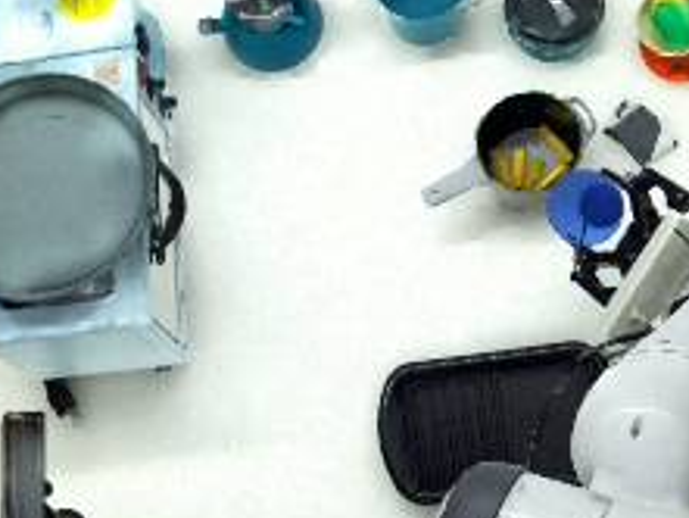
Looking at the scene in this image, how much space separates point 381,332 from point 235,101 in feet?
1.091

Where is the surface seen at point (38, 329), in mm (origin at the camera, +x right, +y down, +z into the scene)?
(-314, 73, 1671)

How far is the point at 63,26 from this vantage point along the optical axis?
1756 millimetres

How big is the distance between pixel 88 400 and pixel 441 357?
0.402 meters

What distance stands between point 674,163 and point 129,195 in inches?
23.86

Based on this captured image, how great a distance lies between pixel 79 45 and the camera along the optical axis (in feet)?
5.734

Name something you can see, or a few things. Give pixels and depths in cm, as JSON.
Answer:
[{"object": "blue cup", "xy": [565, 213], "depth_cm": 173.0}, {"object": "grey pan", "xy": [88, 163], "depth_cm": 170.8}, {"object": "black pot", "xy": [522, 113], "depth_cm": 184.8}, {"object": "teal kettle", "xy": [288, 39], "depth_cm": 188.1}, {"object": "teal pot", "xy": [428, 4], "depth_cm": 192.7}, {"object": "cream bowl", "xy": [643, 10], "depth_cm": 185.7}]

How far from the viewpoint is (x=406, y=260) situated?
1.849 meters

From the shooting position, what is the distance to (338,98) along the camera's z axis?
1913mm

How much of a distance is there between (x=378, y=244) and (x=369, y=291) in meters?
0.055

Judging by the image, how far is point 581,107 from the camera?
1868 millimetres

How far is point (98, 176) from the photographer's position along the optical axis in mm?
1702

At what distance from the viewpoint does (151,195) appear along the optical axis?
1654 millimetres

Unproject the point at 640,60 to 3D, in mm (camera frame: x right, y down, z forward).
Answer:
(334, -224, 1874)

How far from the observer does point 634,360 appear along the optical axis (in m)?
1.210
